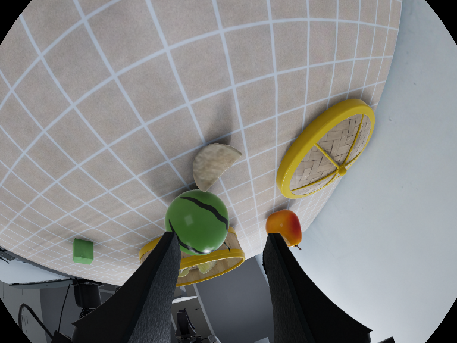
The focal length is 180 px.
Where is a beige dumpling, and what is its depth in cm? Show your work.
Location: (207, 163)
Endpoints: (200, 150), (223, 173)
Apparent span = sqrt((223 - 200)^2 + (173 - 150)^2) = 33 px
Physical span ≈ 3.1 cm
Depth = focal length * physical span / apparent span = 180 * 3.1 / 33 = 16.9 cm
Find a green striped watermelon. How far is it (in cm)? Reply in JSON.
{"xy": [194, 212], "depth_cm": 17.1}
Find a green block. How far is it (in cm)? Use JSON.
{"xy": [85, 256], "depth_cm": 19.4}
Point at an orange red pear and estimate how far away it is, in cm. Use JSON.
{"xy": [290, 221], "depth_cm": 35.0}
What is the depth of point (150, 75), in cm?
10.3
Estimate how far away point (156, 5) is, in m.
0.07
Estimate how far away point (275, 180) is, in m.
0.28
